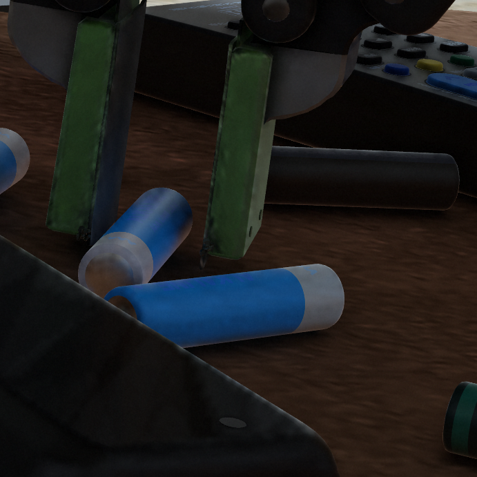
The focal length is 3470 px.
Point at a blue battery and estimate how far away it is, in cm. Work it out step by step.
Location: (254, 302)
Endpoints: (221, 274), (229, 341)
Span in pixels = sqrt((229 - 221)**2 + (341 - 274)**2) = 67 px
Real span ~ 1.0 cm
Distance = focal length * real span / span in pixels = 3470 * 1.0 / 67 = 51.8 cm
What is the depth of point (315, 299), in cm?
54.1
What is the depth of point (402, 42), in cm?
69.3
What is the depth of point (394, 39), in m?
0.695
